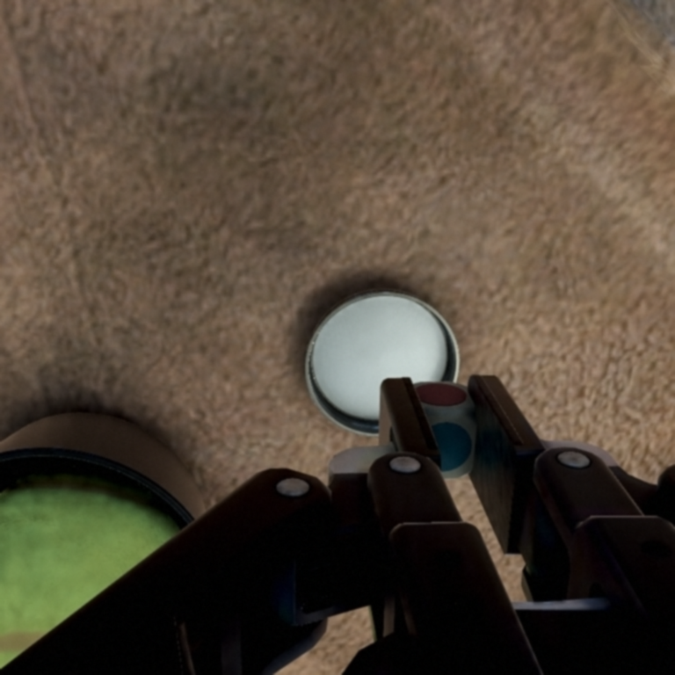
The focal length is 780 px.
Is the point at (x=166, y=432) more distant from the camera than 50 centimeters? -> Nope
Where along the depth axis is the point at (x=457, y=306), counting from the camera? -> Close to 22.9 centimeters.
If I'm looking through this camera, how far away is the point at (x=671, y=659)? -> Roughly 8.2 centimeters.
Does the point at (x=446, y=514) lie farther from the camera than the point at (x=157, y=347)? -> Nope
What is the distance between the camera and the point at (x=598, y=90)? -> Depth: 20.1 centimeters.
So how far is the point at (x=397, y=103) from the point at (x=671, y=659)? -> About 16.0 centimeters apart.
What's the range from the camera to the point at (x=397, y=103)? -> It's roughly 20.8 centimeters from the lens.
